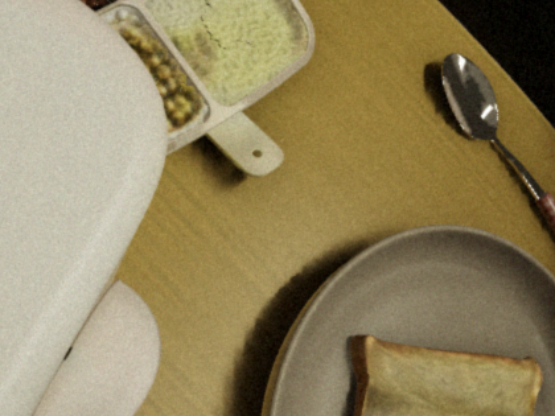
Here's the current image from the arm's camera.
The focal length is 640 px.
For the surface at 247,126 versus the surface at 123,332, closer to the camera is the surface at 123,332.
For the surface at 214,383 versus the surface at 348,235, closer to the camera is the surface at 214,383.
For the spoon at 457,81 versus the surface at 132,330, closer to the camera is the surface at 132,330.
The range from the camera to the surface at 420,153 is thirty-six centimetres.
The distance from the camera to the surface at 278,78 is thirty-two centimetres.
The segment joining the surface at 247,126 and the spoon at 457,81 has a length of fifteen centimetres.
